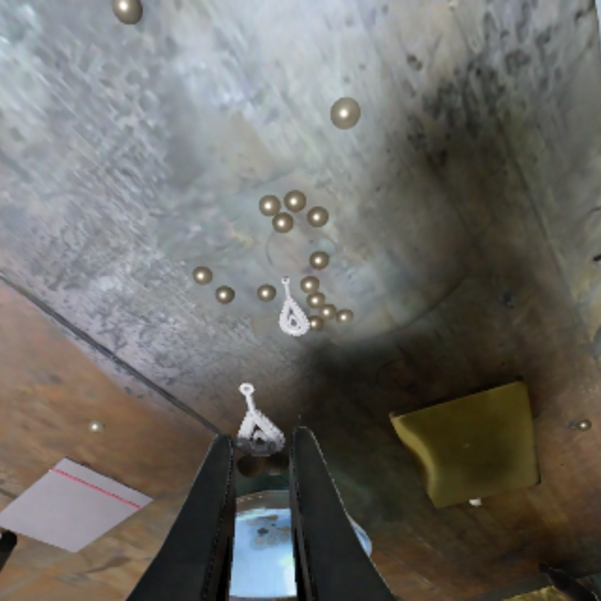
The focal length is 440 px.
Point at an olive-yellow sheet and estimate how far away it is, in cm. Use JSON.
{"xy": [491, 431], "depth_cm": 19.8}
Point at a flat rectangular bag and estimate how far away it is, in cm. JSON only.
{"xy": [53, 508], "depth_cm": 22.0}
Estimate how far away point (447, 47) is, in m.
0.11
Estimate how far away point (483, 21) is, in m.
0.11
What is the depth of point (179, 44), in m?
0.10
